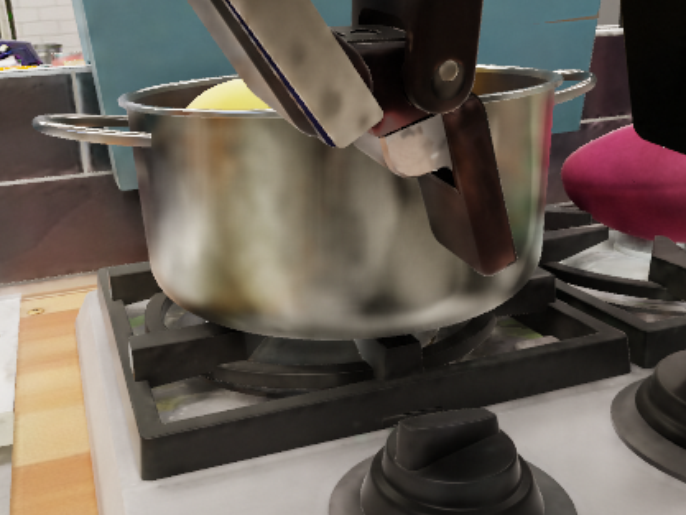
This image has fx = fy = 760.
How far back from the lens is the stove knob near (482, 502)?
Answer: ~14.7 cm
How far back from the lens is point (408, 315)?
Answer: ~18.9 cm
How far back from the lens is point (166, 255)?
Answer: ~20.4 cm
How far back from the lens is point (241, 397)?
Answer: ~21.2 cm
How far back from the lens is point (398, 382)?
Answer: ~19.6 cm
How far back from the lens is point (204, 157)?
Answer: ~18.1 cm
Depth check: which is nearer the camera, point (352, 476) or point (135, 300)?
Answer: point (352, 476)
